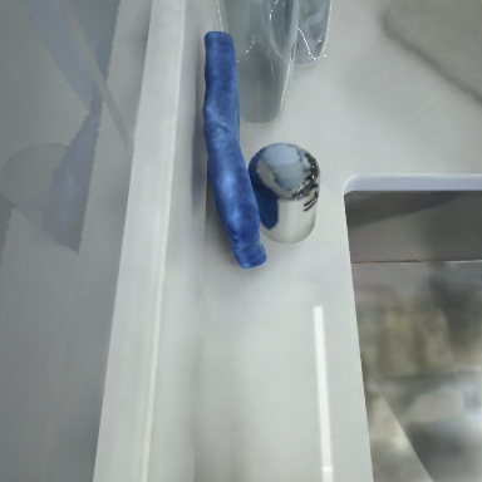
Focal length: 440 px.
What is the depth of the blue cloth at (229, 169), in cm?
23.3
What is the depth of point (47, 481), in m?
0.094
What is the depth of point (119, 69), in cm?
14.9
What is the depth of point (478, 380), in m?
0.407
